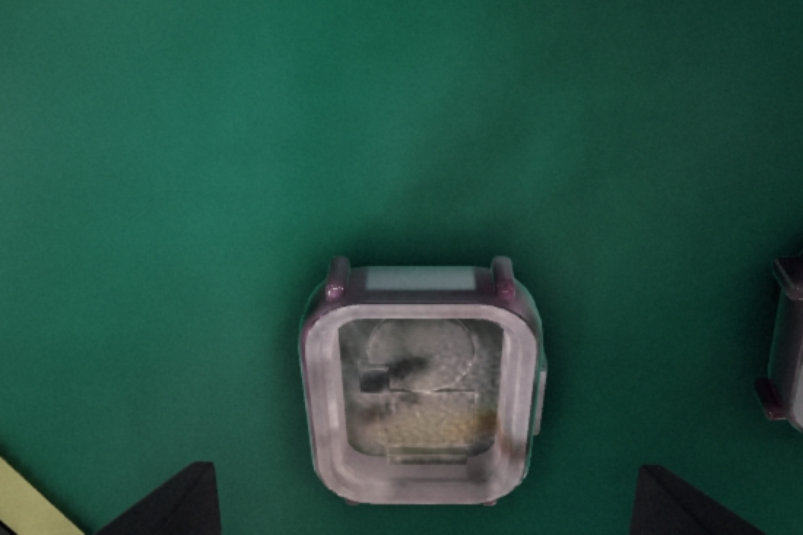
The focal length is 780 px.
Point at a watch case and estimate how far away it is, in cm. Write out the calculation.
Position in the image: (383, 348)
Edge pixels: (302, 380), (546, 380)
Apparent size = 546 - 302 = 244 px
True size: about 3.6 cm
Depth = focal length * true size / apparent size = 780 * 3.6 / 244 = 11.5 cm
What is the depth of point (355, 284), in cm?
11.0
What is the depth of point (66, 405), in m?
0.136
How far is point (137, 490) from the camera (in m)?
0.149
